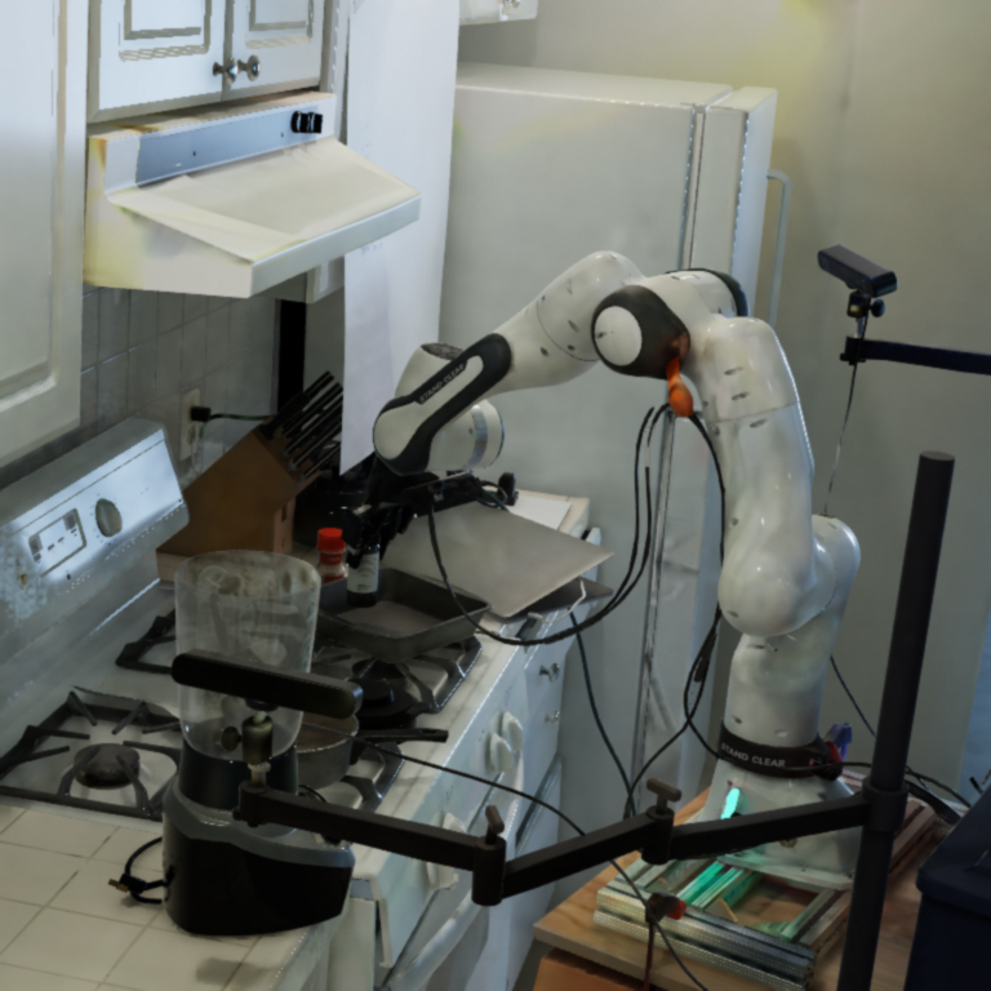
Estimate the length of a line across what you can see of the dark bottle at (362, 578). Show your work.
Real size ≈ 8.2 cm
Edges: (361, 607), (364, 552)
Size in the image = √((364 - 361)² + (607 - 552)²) = 55 px
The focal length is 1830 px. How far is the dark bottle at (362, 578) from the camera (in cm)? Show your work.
Depth = focal length · real size / size in the image = 1830 · 8.2 / 55 = 272.8 cm
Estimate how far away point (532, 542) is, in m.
2.934
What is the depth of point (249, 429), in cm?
341.2
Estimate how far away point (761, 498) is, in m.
2.053
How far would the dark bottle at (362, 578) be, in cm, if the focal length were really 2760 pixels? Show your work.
Depth = focal length · real size / size in the image = 2760 · 8.2 / 55 = 411.5 cm
